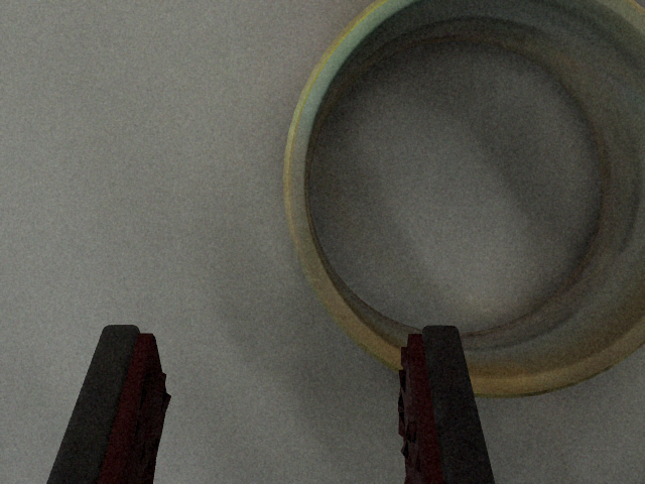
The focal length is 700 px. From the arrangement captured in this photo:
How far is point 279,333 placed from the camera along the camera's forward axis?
203mm

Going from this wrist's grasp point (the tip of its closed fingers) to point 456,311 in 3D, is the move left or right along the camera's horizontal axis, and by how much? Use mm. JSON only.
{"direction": "right", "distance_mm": 45}

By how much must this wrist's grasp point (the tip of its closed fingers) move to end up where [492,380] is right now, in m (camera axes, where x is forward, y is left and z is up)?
(0.040, -0.043, -0.010)

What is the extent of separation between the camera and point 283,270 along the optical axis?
0.203 metres

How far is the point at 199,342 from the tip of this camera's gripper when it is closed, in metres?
0.099

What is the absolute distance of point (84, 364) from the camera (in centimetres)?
20.4

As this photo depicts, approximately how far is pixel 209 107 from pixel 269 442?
9.9 centimetres

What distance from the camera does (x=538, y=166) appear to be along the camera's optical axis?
20.1 cm

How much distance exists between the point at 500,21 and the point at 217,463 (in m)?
0.146

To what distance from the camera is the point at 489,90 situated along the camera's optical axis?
20.0 cm

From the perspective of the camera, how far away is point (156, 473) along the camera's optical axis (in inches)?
8.09

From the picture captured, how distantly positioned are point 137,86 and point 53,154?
0.031 metres

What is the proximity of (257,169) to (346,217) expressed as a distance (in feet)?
0.095

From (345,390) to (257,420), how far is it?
0.027 meters

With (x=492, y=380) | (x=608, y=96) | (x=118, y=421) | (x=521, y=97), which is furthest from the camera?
(x=521, y=97)

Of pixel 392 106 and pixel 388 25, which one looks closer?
pixel 388 25

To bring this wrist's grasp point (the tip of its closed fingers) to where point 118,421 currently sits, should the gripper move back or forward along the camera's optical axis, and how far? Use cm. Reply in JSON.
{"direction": "back", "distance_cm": 1.8}

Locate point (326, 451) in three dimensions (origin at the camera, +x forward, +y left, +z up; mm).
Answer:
(205, -1, -62)

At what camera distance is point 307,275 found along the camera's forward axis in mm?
149

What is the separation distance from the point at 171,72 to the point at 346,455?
122 millimetres

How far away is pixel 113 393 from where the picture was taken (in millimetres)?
95

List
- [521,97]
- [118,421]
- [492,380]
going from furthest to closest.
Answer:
[521,97], [492,380], [118,421]

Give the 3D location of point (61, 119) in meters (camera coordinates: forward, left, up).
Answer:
(0.200, 0.075, 0.035)

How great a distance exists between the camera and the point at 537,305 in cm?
20.3

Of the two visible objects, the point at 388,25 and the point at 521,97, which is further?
the point at 521,97

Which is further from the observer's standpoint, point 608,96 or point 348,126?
point 348,126

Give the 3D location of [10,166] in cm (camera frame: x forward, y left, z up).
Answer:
(20.1, 9.0, 2.2)
